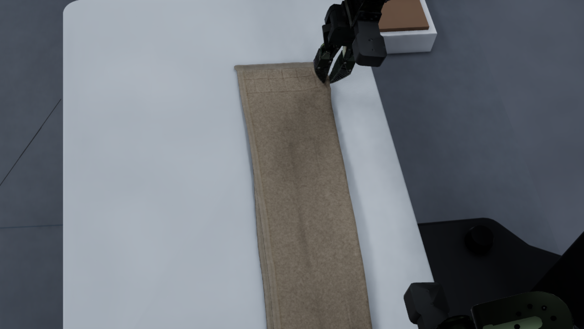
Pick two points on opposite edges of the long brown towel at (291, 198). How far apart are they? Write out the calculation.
True size ≈ 16.5 cm
Edges: (255, 203), (348, 191)
Apparent size = √((348 − 255)² + (203 − 191)²) = 94 px
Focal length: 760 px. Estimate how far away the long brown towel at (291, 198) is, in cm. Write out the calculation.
Distance = focal length × true size ÷ apparent size = 760 × 16.5 ÷ 94 = 133.4 cm
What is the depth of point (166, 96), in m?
1.436
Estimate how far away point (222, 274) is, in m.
1.242
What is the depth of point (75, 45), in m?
1.478
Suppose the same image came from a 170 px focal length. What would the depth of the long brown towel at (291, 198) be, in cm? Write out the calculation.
Distance = focal length × true size ÷ apparent size = 170 × 16.5 ÷ 94 = 29.8 cm
